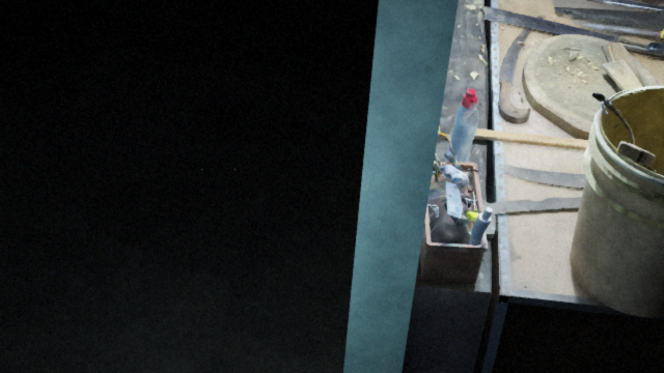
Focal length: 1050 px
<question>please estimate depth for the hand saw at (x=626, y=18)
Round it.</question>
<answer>Approximately 10 feet</answer>
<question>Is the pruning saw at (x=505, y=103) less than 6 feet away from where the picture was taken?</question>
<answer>No</answer>
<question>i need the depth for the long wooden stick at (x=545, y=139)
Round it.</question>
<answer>Approximately 8 feet</answer>
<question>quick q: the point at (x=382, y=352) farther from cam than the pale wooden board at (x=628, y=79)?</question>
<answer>No</answer>
